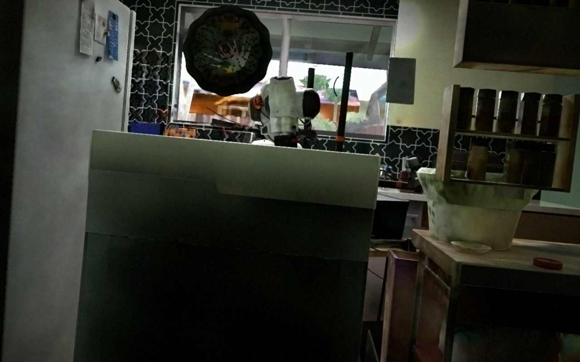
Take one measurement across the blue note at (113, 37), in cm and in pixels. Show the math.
Actual size ≈ 17.0 cm
Edges: (113, 12), (113, 59)
Size in the image = 59 − 12 = 47 px
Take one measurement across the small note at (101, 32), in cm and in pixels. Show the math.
Actual size ≈ 9.0 cm
Edges: (101, 42), (102, 17)
Size in the image = √((102 − 101)² + (42 − 17)²) = 25 px
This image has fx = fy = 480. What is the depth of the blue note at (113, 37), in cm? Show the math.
Depth = focal length × actual size / size in the image = 480 × 17.0 / 47 = 173.6 cm
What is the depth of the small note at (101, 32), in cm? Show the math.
Depth = focal length × actual size / size in the image = 480 × 9.0 / 25 = 172.8 cm
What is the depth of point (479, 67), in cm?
118.2
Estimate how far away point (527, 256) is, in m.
1.312
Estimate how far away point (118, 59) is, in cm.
186.9
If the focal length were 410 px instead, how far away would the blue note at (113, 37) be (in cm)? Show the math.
Depth = focal length × actual size / size in the image = 410 × 17.0 / 47 = 148.3 cm
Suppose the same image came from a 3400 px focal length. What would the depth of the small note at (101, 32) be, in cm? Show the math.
Depth = focal length × actual size / size in the image = 3400 × 9.0 / 25 = 1224.0 cm
